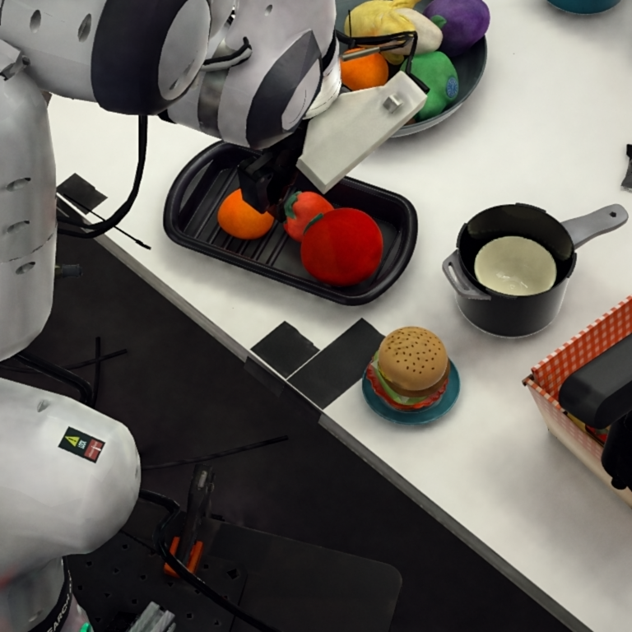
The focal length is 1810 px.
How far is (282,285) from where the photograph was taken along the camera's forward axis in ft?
5.999

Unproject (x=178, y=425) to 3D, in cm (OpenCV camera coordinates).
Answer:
(-19.9, 16.0, 262.8)

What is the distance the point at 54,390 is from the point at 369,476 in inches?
18.91

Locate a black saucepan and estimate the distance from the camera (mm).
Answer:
(471, 295), 1735 mm

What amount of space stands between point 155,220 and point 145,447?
79.1cm

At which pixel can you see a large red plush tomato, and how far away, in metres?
(344,259), 1.766 metres

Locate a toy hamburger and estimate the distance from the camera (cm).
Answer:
[415, 379], 169.6 cm

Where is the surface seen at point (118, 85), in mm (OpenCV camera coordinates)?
(-121, -141, 1109)

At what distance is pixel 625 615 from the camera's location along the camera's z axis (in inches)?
63.95

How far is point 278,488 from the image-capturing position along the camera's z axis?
2.572 metres

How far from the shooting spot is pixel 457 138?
194.9 cm

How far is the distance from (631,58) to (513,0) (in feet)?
0.509

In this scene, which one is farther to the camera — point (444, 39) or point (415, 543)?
point (415, 543)

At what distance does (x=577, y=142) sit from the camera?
1.950 metres

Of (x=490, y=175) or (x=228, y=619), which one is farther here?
(x=490, y=175)

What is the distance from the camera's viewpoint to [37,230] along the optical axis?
1138mm

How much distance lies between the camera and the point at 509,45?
2.032m

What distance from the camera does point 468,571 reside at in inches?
98.53

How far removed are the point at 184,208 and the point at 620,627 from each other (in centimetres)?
61.1
